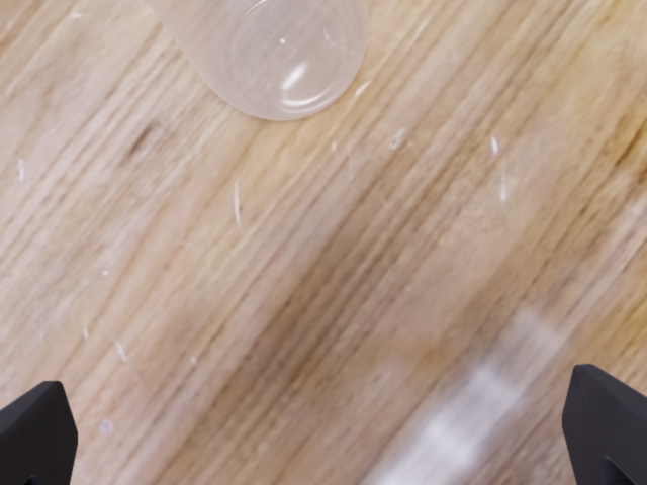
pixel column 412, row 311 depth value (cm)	22.9
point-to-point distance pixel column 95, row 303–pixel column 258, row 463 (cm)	8.5
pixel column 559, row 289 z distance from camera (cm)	22.4
